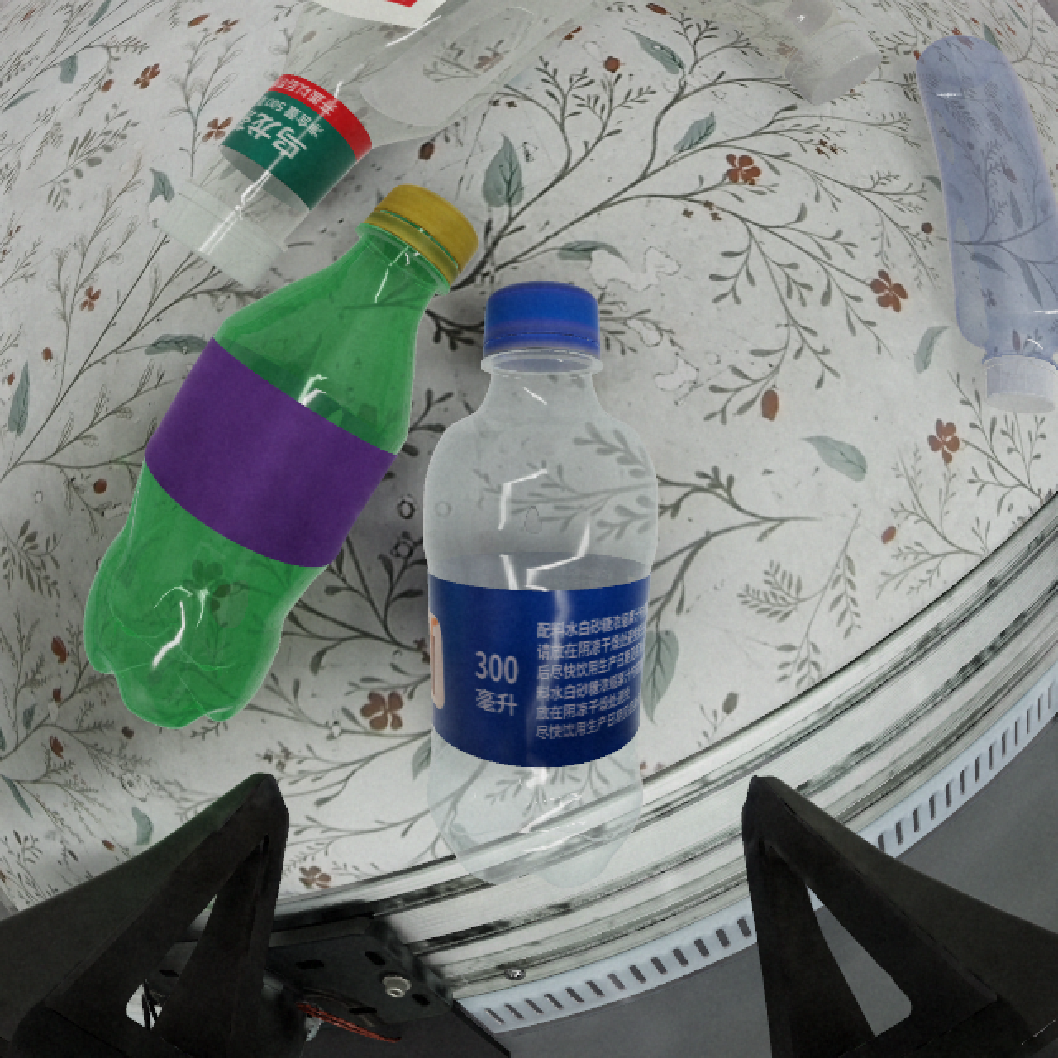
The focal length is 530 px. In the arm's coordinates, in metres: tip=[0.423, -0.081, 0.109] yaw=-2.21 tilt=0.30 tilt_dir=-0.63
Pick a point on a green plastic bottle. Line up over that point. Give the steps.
Green plastic bottle: at (278, 405)
Going straight down, the gripper lands at: (515, 767)
Gap right in the image ≈ -0.051 m
Gap up in the image ≈ 0.079 m
Image right, in the arm's axes = (cos(yaw), sin(yaw)) = (cos(-2.21), sin(-2.21)) = (-0.597, -0.803)
Image up, in the arm's axes = (-sin(yaw), cos(yaw)) = (0.803, -0.597)
Move = gap right × image right + gap up × image up = -0.051 × (-0.597, -0.803) + 0.079 × (0.803, -0.597) = (0.094, -0.006) m
Goal = tip + move = (0.423, -0.081) + (0.094, -0.006) = (0.517, -0.087) m
Length of the move = √(0.094² + (-0.006)²) = 0.094 m
Already lined up (within 0.02 m)? 0.094 ≥ 0.02, so no
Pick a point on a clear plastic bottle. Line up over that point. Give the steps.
Clear plastic bottle: at (552, 463)
Going straight down, the gripper lands at: (515, 767)
Gap right in the image ≈ 0.007 m
Gap up in the image ≈ 0.068 m
Image right, in the arm's axes = (cos(yaw), sin(yaw)) = (cos(-2.21), sin(-2.21)) = (-0.597, -0.803)
Image up, in the arm's axes = (-sin(yaw), cos(yaw)) = (0.803, -0.597)
Move = gap right × image right + gap up × image up = 0.007 × (-0.597, -0.803) + 0.068 × (0.803, -0.597) = (0.050, -0.046) m
Goal = tip + move = (0.423, -0.081) + (0.050, -0.046) = (0.473, -0.127) m
Length of the move = √(0.050² + (-0.046)²) = 0.068 m
Already lined up (within 0.02 m)? 0.068 ≥ 0.02, so no
